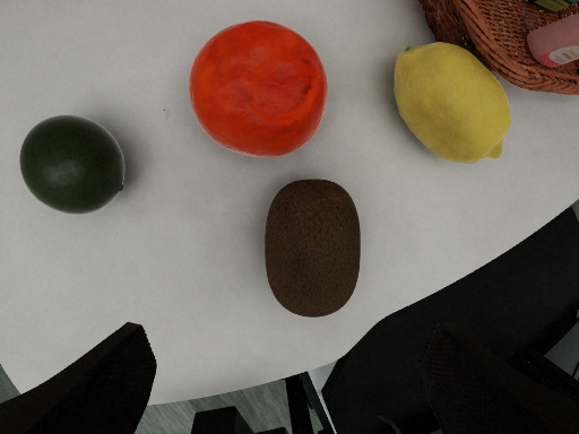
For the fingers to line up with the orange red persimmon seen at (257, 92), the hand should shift 14 mm to the left.
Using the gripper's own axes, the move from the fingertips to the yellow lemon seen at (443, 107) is 82 mm to the right, 80 mm up and 77 mm forward.
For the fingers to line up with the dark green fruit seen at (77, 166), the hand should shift 106 mm to the left.
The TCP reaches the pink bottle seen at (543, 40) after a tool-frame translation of 219 mm to the right, 166 mm up and 116 mm forward.
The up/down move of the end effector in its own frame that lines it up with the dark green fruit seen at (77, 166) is 54 mm up.
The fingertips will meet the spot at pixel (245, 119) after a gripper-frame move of 19 mm to the left, 68 mm up and 65 mm forward.
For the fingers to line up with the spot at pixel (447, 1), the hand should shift 97 mm to the right.
